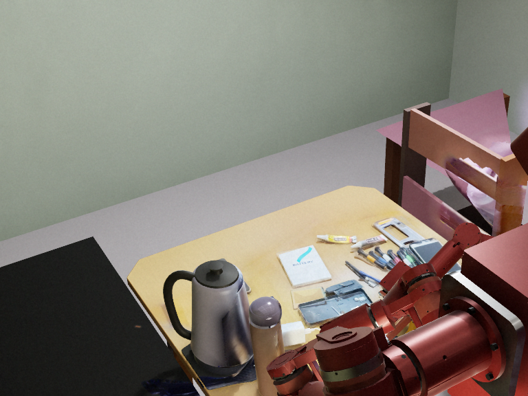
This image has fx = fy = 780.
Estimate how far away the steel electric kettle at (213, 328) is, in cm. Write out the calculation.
Real span: about 24.5 cm
Opposite edges: (198, 266), (225, 374)
Apparent span = sqrt((225 - 198)^2 + (374 - 266)^2) = 111 px
Depth = focal length * real span / apparent span = 780 * 24.5 / 111 = 172.2 cm
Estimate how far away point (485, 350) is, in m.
1.09
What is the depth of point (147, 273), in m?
1.99
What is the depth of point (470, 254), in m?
1.15
